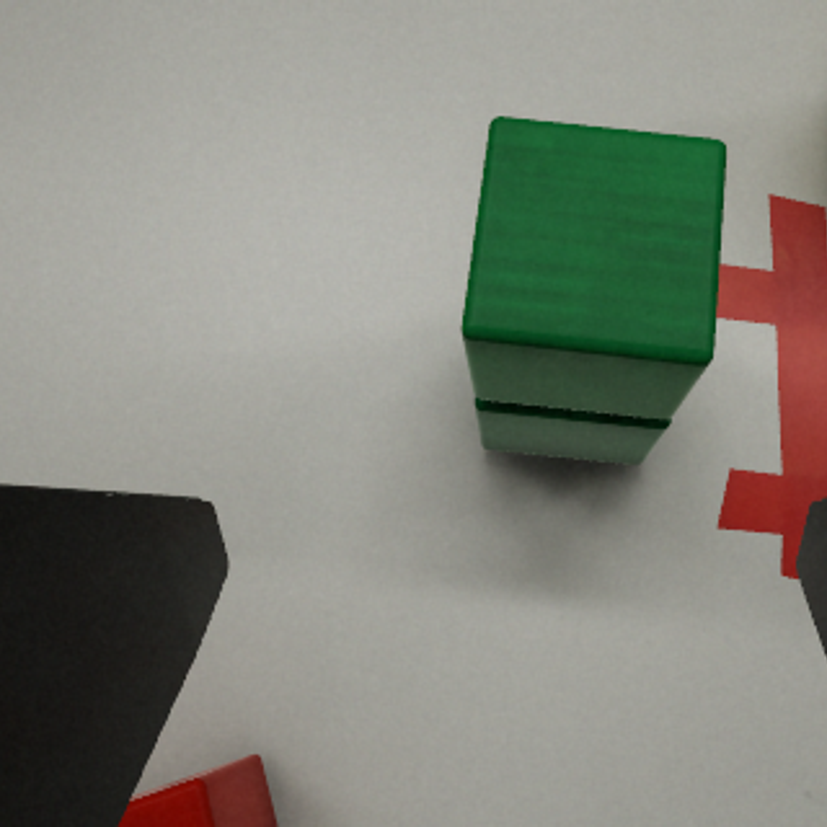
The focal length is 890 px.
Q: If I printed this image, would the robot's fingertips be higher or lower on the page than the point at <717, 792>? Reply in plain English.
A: In the image, the robot's fingertips appear higher than the point at <717, 792>.
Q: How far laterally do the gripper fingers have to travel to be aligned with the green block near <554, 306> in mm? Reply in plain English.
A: About 7 mm to the right, I think.
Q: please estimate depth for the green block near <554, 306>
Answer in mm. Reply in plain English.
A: About 174 mm from the camera.
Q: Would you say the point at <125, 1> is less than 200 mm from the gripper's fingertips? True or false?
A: False
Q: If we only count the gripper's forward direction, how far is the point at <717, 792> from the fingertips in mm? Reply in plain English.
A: The point at <717, 792>: 56 mm.
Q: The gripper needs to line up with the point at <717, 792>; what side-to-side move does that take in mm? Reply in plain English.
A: Should be 54 mm to the right.
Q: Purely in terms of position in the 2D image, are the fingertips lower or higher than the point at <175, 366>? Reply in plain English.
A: The fingertips are lower in the 2D image.
